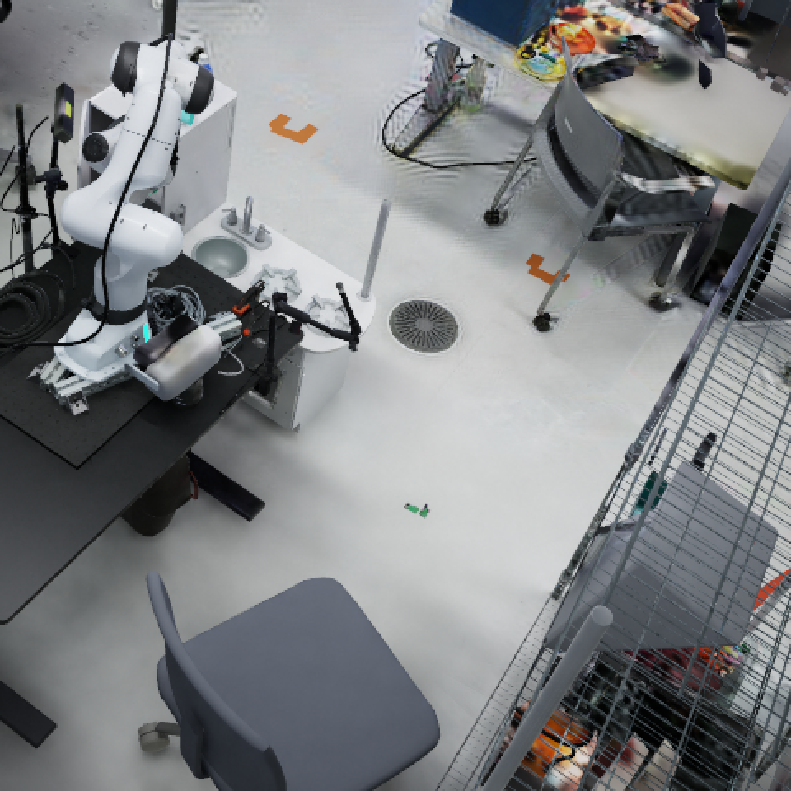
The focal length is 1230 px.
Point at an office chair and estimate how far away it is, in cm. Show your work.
Location: (358, 730)
Edge pixels: (156, 680), (418, 688)
Size in pixels = √((418 − 156)² + (688 − 680)²) = 262 px
Physical size ≈ 56.2 cm
Distance from the camera = focal length × physical size ÷ size in pixels = 1230 × 56.2 ÷ 262 = 263.8 cm
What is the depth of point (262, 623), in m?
2.72
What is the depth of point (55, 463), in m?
2.62
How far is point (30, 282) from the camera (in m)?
2.89
